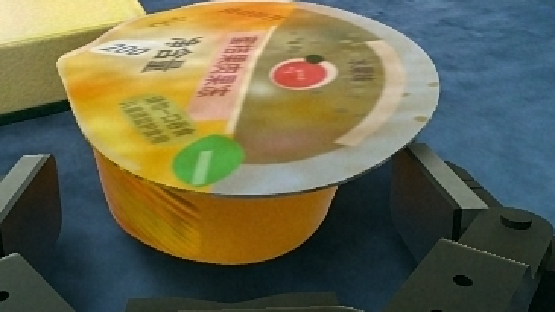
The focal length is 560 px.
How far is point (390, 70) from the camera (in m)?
0.15
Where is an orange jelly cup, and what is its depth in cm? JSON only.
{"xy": [177, 128], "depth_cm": 12.9}
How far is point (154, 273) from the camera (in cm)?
14.2
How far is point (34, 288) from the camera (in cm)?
7.6
